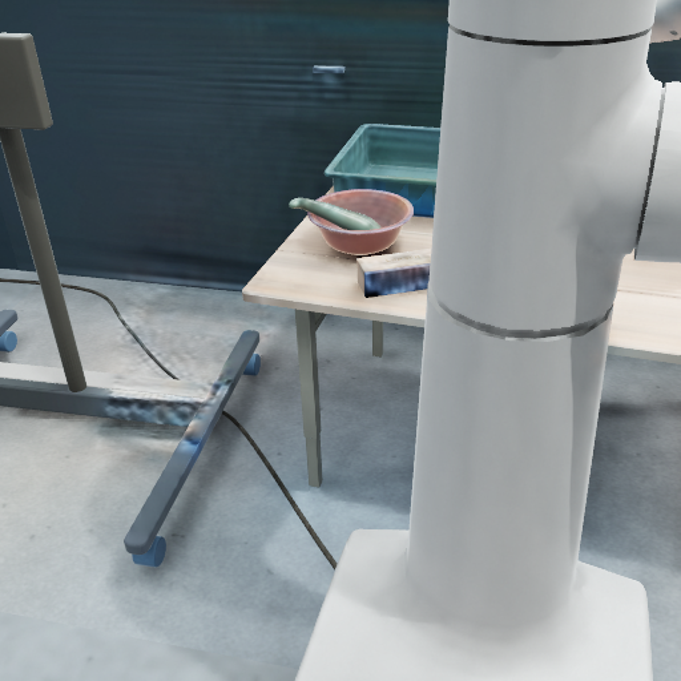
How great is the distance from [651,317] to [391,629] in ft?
1.779

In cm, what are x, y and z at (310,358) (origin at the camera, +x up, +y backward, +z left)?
(-2.9, -126.7, 4.9)

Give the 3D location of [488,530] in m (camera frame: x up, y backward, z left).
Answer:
(-0.172, -0.708, -0.134)

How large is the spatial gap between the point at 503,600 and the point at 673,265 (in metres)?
0.648

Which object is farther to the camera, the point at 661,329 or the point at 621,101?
the point at 661,329

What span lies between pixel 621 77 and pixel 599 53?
0.028 m

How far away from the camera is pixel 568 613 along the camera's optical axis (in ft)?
2.638

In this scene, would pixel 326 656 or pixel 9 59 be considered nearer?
pixel 326 656

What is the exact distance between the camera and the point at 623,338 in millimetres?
1007

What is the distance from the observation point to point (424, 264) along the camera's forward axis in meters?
1.109

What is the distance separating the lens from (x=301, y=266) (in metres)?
1.198

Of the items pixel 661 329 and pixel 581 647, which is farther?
pixel 661 329

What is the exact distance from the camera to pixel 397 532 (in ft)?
3.166

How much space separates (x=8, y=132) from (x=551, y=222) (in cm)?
103.5

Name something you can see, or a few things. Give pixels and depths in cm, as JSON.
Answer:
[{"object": "green cucumber", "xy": [335, 214], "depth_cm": 120.8}, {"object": "eraser", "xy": [375, 278], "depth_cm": 109.6}]

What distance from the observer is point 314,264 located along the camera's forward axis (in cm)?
120.4

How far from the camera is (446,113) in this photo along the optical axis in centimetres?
57.9

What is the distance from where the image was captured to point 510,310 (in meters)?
0.595
